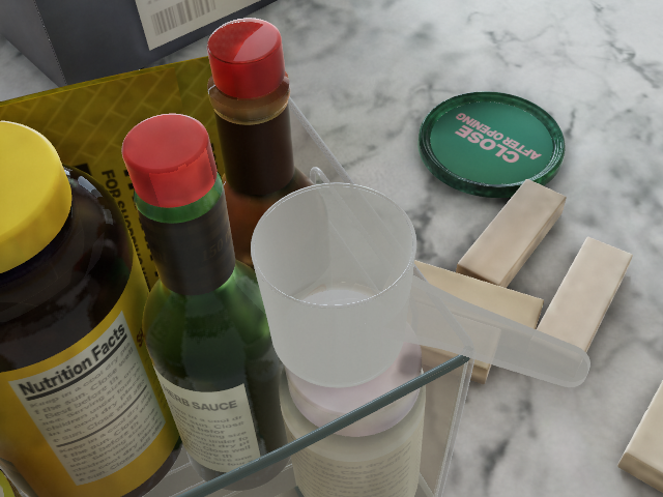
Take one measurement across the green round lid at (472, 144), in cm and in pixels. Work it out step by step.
Actual size ≈ 8.7 cm
Endpoints: (417, 144), (565, 144)
Size in the image = 565 - 417 = 148 px
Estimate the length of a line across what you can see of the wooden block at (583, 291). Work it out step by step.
Actual size ≈ 2.5 cm
Endpoints: (562, 281), (609, 304)
Size in the image = √((609 - 562)² + (304 - 281)²) = 52 px
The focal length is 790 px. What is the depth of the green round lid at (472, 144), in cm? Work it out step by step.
Depth = focal length × actual size / size in the image = 790 × 8.7 / 148 = 46.4 cm
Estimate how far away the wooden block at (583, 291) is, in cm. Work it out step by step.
Depth = focal length × actual size / size in the image = 790 × 2.5 / 52 = 38.0 cm
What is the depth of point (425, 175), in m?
0.463
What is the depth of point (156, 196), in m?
0.213
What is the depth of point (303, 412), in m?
0.263
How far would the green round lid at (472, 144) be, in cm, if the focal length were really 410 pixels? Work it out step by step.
Depth = focal length × actual size / size in the image = 410 × 8.7 / 148 = 24.1 cm
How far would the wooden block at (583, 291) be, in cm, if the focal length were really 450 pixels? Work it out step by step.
Depth = focal length × actual size / size in the image = 450 × 2.5 / 52 = 21.6 cm
